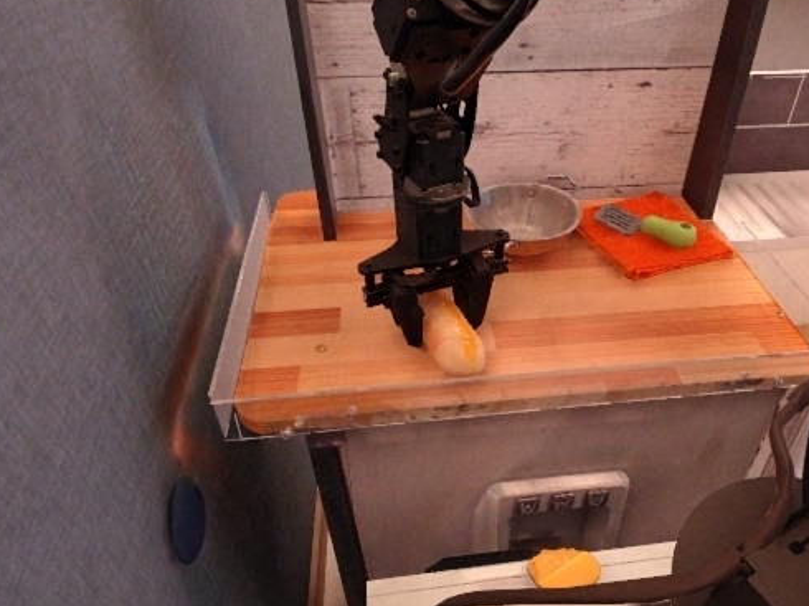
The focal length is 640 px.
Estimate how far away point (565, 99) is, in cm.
53.9
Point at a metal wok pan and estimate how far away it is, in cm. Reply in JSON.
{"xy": [499, 208], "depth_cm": 56.4}
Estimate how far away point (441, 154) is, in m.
0.350
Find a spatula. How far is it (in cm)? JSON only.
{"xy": [685, 238], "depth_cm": 51.8}
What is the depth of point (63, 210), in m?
0.337
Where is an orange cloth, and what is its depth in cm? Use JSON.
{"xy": [643, 260], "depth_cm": 51.6}
